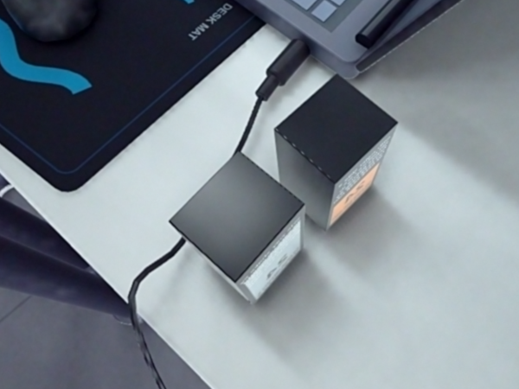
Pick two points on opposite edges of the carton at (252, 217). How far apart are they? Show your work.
Real size ~ 3.5 cm
Edges: (209, 264), (283, 185)
Size in the image = sqrt((283 - 209)**2 + (264 - 185)**2) = 108 px
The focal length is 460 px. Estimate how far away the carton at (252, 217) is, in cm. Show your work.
Depth = focal length * real size / size in the image = 460 * 3.5 / 108 = 14.9 cm
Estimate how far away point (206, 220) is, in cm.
15.5
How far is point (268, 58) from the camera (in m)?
0.261
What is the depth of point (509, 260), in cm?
21.2
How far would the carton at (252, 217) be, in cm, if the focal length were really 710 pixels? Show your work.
Depth = focal length * real size / size in the image = 710 * 3.5 / 108 = 23.0 cm
